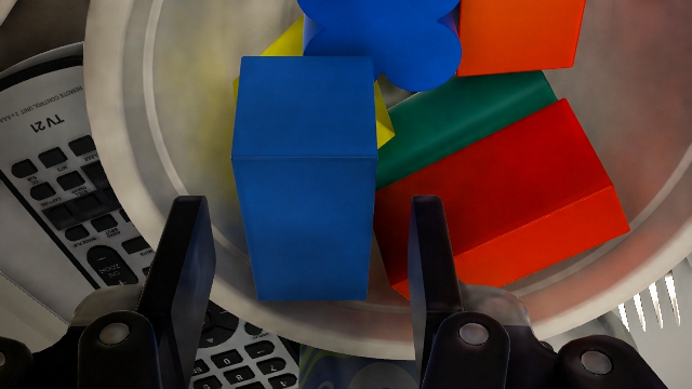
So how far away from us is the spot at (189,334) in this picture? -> About 135 millimeters.
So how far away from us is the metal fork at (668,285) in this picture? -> About 246 millimeters.
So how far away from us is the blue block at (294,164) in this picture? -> About 137 millimeters.
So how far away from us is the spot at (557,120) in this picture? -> About 174 millimeters.
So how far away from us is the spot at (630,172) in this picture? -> About 188 millimeters.
